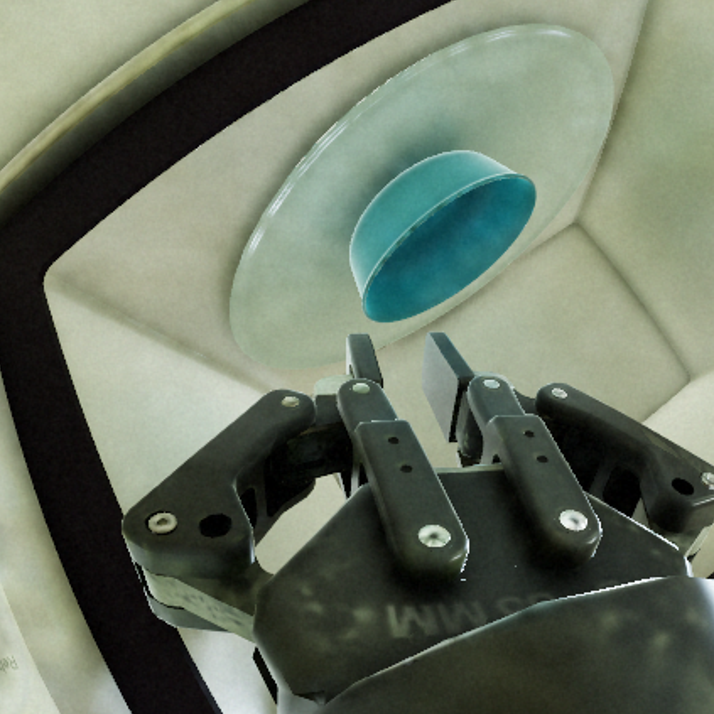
How much further away from here is the blue bowl at <454, 193> than the point at <132, 73>?
Answer:
about 4.3 centimetres
Depth of the point at <245, 17> from the viewer?
Answer:
about 16.6 centimetres
For this photo, is the point at <302, 480> or the point at <461, 313> closer to the camera?
Answer:
the point at <302, 480>
How much larger is the depth of the point at <98, 2> than that of the point at <697, 618>?
Answer:
about 10.3 centimetres
Estimate the real-world distance between the point at <132, 73> and the blue bowl at <454, 193>.
Answer:
about 14.4 centimetres
